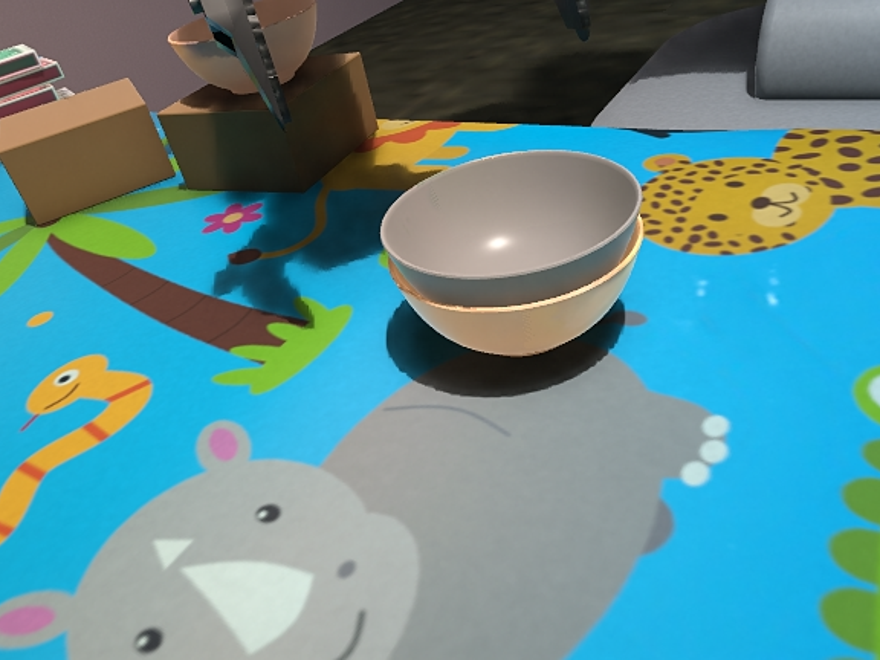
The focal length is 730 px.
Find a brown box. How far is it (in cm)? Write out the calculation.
Pixel: (89, 132)
Edge pixels: (9, 176), (154, 123)
Size in pixels = √((154 − 9)² + (176 − 123)²) = 154 px
Physical size ≈ 8.2 cm
Distance from the camera = focal length × physical size ÷ size in pixels = 730 × 8.2 ÷ 154 = 38.9 cm
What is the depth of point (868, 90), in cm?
72.4
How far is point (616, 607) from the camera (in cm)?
15.7
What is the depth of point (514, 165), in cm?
25.1
